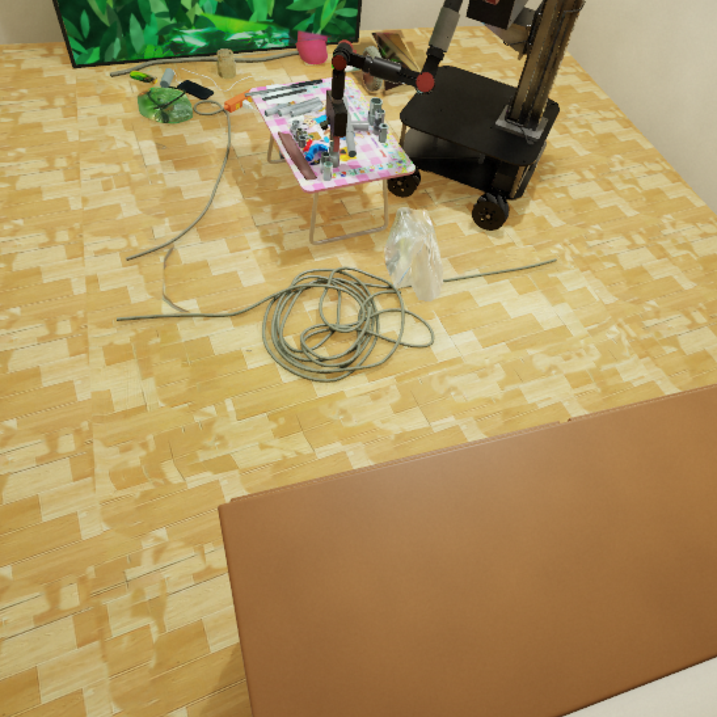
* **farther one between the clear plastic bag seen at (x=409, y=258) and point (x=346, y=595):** The clear plastic bag seen at (x=409, y=258)
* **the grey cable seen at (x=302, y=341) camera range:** 208.3 cm
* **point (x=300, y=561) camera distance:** 91.2 cm
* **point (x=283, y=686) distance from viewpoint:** 81.4 cm
